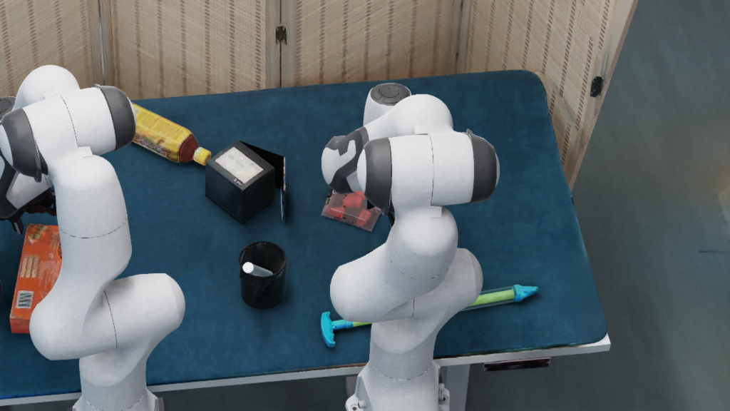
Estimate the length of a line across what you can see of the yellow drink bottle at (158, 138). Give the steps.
Physical size ≈ 6.8 cm
Opposite edges: (153, 151), (168, 119)
Size in the image = √((168 − 153)² + (151 − 119)²) = 35 px
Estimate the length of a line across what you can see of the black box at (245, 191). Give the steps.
Physical size ≈ 15.3 cm
Opposite edges: (245, 142), (245, 222)
Size in the image = 222 − 142 = 80 px
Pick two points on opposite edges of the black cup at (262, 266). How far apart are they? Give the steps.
Physical size ≈ 12.7 cm
Opposite edges: (262, 241), (262, 309)
Size in the image = 309 − 241 = 68 px
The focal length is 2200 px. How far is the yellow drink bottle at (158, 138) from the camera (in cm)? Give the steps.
Depth = focal length × physical size ÷ size in the image = 2200 × 6.8 ÷ 35 = 427.4 cm
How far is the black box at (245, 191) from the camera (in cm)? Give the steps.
Depth = focal length × physical size ÷ size in the image = 2200 × 15.3 ÷ 80 = 420.8 cm
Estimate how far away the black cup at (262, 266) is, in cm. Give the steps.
Depth = focal length × physical size ÷ size in the image = 2200 × 12.7 ÷ 68 = 410.9 cm
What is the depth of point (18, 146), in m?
3.44
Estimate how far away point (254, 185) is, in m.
4.16
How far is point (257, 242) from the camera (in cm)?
405.7
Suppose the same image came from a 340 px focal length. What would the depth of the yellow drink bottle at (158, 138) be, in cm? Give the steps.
Depth = focal length × physical size ÷ size in the image = 340 × 6.8 ÷ 35 = 66.1 cm
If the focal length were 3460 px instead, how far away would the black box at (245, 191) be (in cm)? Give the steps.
Depth = focal length × physical size ÷ size in the image = 3460 × 15.3 ÷ 80 = 661.7 cm
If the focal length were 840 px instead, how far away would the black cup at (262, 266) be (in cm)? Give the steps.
Depth = focal length × physical size ÷ size in the image = 840 × 12.7 ÷ 68 = 156.9 cm
